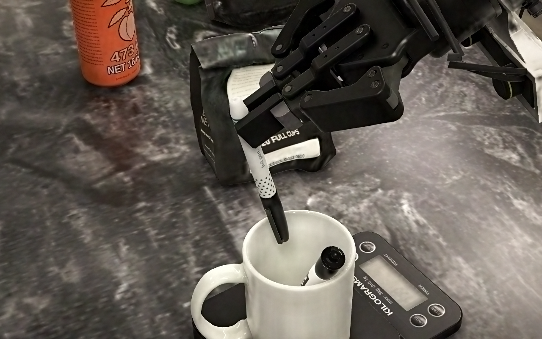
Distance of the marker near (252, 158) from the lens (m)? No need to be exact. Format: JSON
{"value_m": 0.62}
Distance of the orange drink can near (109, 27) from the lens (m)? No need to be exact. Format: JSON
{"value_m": 0.99}
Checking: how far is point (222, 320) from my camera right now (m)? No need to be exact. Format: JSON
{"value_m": 0.74}
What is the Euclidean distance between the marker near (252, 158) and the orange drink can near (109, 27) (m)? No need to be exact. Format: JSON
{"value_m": 0.43}
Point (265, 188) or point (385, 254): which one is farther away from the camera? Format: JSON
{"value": "point (385, 254)"}
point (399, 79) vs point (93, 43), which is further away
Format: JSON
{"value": "point (93, 43)"}
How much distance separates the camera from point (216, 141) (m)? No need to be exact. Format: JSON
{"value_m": 0.88}
